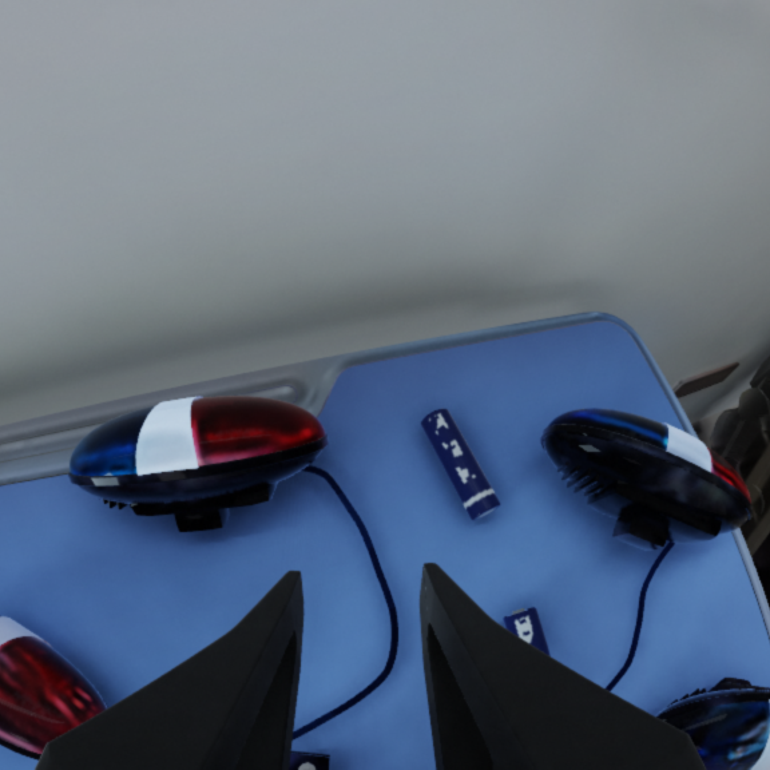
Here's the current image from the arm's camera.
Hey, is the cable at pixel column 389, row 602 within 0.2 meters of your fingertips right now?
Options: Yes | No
Yes
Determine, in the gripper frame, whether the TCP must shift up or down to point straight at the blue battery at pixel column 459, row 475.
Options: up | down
down
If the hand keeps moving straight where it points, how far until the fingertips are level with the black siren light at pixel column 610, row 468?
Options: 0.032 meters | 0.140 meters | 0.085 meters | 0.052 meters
0.052 meters
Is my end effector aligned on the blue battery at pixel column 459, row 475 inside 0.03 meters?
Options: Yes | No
No
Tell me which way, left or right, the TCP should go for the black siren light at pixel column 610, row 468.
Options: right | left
right
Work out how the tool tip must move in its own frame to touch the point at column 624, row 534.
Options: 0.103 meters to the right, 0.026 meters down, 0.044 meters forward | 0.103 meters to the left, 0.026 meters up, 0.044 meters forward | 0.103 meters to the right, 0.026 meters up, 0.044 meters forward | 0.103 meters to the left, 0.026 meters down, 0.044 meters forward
0.103 meters to the right, 0.026 meters down, 0.044 meters forward
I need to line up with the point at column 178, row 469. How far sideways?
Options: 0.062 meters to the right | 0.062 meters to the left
0.062 meters to the left
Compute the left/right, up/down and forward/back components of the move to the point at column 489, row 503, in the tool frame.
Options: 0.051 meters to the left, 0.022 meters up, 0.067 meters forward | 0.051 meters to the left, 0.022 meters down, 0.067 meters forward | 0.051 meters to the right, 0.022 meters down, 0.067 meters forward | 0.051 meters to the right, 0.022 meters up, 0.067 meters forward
0.051 meters to the right, 0.022 meters down, 0.067 meters forward
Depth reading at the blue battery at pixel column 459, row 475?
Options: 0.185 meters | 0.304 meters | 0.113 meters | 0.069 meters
0.185 meters
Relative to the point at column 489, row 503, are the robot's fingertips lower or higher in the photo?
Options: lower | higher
lower
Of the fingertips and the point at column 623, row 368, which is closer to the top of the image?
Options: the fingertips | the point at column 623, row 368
the point at column 623, row 368
